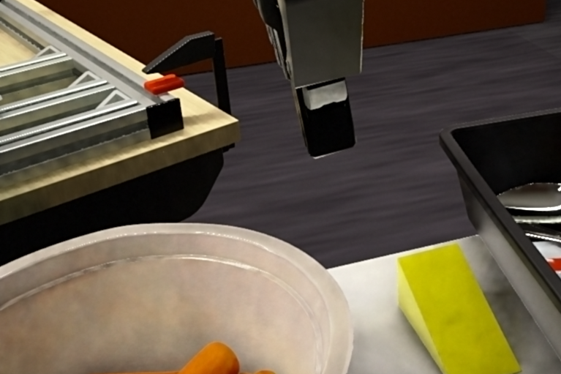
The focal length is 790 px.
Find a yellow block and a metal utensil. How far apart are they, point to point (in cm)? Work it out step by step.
Yellow block: at (479, 352), depth ≈ 32.0 cm
Metal utensil: at (549, 235), depth ≈ 39.4 cm
Gap in the image plane ≈ 5.8 cm
Depth gap = 39.4 - 32.0 = 7.4 cm
Total distance = √(gap in the image plane² + depth gap²) = √(5.8² + 7.4²) = 9.4 cm
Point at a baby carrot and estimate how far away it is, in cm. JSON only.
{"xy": [212, 370], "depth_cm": 29.0}
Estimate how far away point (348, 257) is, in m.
1.921
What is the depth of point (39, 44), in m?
1.068
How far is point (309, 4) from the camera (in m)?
0.259
